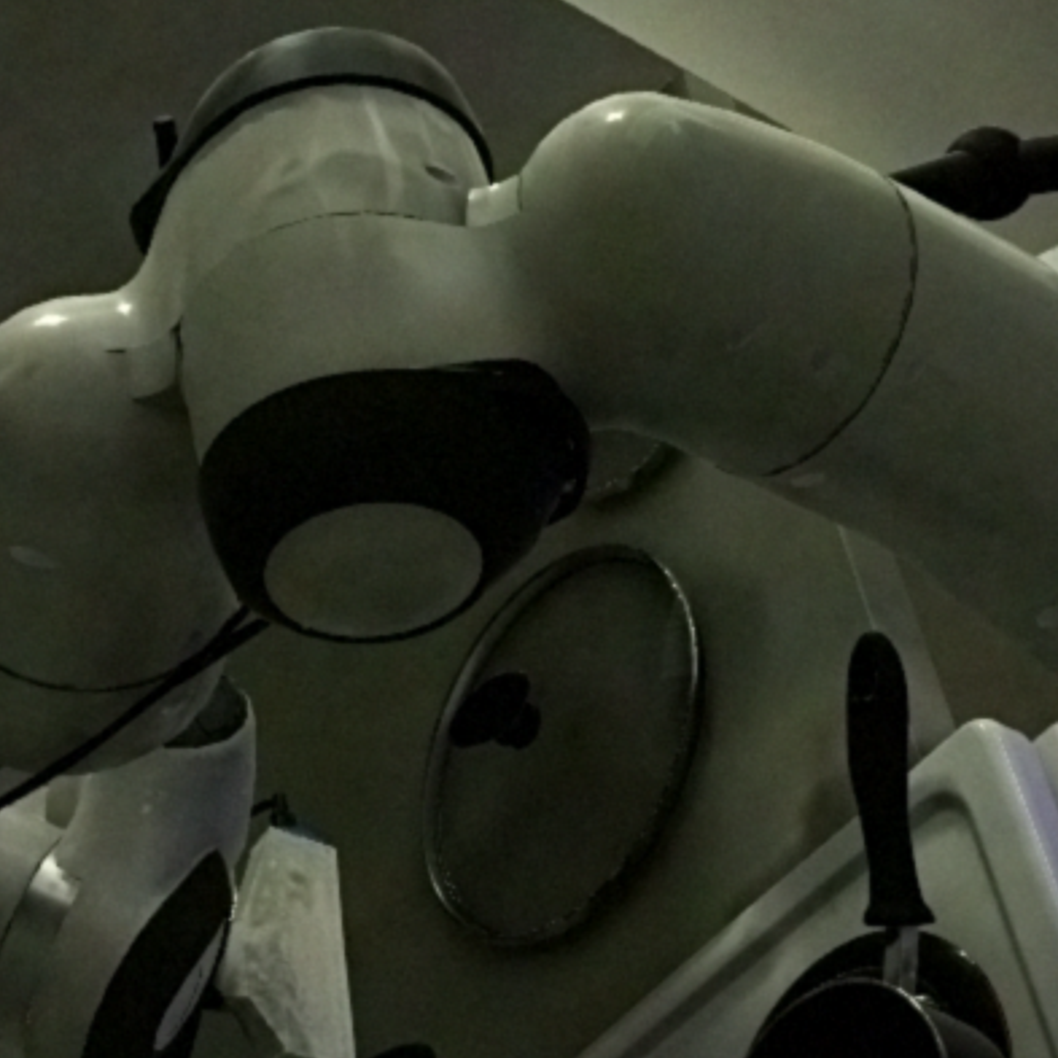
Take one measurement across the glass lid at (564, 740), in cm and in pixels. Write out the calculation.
True size ≈ 23.1 cm
Edges: (468, 933), (656, 557)
Size in the image = sqrt((656 - 468)^2 + (933 - 557)^2) = 420 px
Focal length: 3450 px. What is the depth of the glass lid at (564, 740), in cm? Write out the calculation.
Depth = focal length * true size / size in the image = 3450 * 23.1 / 420 = 189.8 cm
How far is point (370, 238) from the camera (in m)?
1.078
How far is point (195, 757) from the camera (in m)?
1.406
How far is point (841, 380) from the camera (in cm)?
109.4
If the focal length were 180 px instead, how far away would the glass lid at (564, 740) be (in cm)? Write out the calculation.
Depth = focal length * true size / size in the image = 180 * 23.1 / 420 = 9.9 cm
